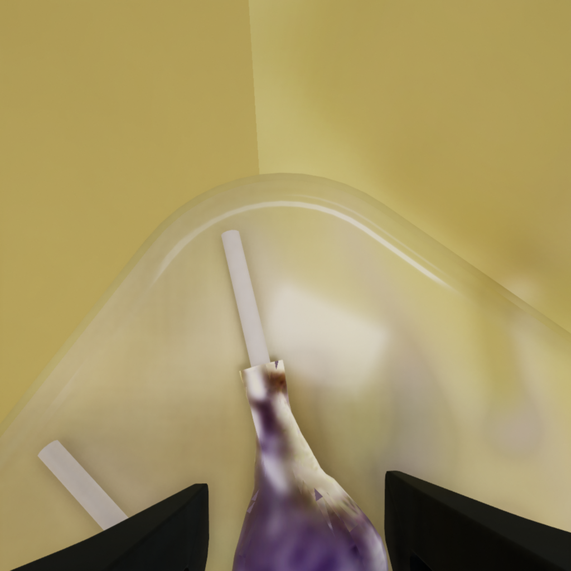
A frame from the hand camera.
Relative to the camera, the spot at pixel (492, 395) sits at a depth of 3.3 inches.
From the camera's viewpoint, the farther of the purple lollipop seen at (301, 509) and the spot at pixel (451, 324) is the spot at pixel (451, 324).
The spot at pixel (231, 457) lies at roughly 3.1 inches from the camera.
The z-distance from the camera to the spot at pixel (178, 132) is 2.4 inches.
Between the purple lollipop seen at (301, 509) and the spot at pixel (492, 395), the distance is 2.1 inches.
